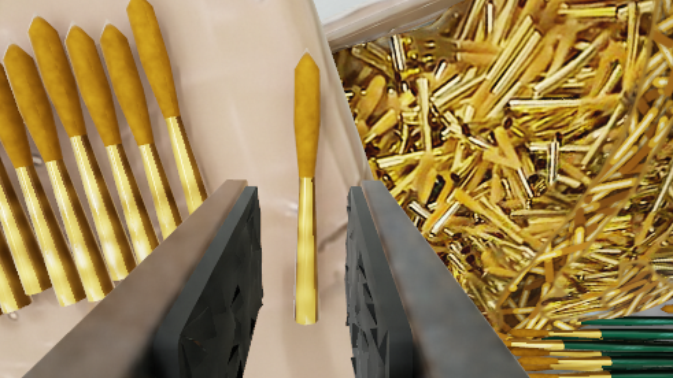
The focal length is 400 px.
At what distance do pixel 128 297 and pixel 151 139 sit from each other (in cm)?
6.9

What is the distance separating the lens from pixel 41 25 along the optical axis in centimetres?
9.0

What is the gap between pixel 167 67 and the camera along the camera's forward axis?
91mm

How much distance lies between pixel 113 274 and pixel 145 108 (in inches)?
1.69

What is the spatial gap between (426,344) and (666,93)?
278mm

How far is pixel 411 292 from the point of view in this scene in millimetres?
38

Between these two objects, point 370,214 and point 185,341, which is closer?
point 185,341

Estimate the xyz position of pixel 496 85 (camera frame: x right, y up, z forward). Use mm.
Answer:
(93, 61, 233)

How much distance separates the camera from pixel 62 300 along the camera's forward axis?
10.2 cm

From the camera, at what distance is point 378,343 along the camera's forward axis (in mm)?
35

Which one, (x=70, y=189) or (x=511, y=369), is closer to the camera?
(x=511, y=369)

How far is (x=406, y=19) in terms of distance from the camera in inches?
9.30

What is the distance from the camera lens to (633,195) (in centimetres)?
24.6

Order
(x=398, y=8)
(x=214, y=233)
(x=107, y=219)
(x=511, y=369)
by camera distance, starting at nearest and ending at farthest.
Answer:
(x=511, y=369), (x=214, y=233), (x=107, y=219), (x=398, y=8)

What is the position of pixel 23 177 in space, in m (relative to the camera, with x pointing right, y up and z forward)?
(-0.078, 0.003, 0.098)

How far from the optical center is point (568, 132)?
231mm

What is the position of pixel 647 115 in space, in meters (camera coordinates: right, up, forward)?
(0.179, 0.042, 0.231)

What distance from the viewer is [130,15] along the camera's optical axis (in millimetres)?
88

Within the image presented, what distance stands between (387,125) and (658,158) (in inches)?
6.34

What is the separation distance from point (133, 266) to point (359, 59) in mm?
189

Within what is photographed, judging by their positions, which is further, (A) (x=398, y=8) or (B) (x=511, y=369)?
(A) (x=398, y=8)

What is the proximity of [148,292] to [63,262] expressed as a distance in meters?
0.085

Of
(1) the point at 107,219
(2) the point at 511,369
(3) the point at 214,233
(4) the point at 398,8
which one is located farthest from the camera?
(4) the point at 398,8
